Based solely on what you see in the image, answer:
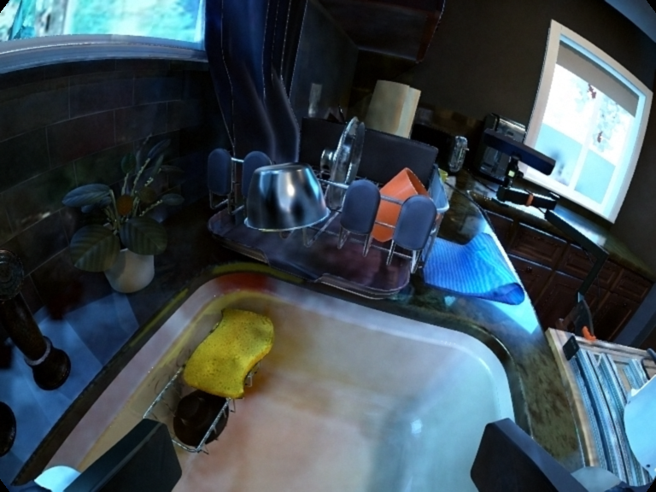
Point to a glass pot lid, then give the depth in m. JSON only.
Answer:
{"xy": [331, 158], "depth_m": 0.408}

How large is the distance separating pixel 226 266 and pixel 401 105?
601 mm

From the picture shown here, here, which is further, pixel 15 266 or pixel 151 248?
pixel 151 248

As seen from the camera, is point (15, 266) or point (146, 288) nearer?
point (15, 266)

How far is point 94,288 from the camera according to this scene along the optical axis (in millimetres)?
248

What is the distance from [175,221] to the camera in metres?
0.408

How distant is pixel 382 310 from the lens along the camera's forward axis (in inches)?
13.66

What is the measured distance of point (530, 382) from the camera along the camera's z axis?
0.238m

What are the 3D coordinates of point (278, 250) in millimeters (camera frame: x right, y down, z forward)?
(-67, 6, 373)

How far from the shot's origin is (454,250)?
0.475 metres

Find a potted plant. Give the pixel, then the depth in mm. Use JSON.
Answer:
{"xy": [91, 245], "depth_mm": 183}

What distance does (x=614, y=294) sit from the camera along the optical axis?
906 mm

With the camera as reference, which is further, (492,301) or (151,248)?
(492,301)

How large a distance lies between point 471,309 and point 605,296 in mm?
1443

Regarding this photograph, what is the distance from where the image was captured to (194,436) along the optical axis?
235 millimetres

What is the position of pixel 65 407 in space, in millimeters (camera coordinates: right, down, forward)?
(-222, 136, 129)

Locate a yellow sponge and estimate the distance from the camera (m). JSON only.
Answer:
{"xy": [218, 362], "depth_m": 0.279}

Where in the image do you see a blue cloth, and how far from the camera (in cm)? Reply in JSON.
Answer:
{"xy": [479, 263], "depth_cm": 42.4}

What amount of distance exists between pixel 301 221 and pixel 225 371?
0.186 m

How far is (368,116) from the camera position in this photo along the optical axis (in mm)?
715

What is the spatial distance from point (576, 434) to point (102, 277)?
59.8 centimetres

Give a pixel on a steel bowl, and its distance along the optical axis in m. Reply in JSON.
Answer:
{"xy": [293, 196], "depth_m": 0.244}
